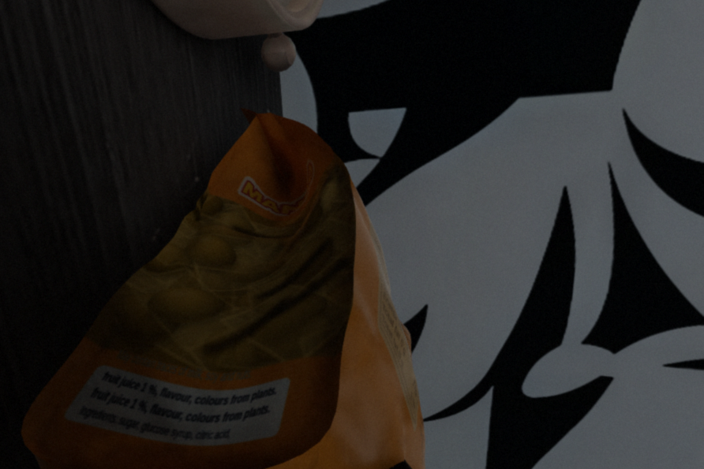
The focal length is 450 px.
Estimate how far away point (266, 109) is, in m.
0.238
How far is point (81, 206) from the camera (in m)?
0.121
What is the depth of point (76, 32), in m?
0.117
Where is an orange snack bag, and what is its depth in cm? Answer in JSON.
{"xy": [293, 344], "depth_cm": 8.1}
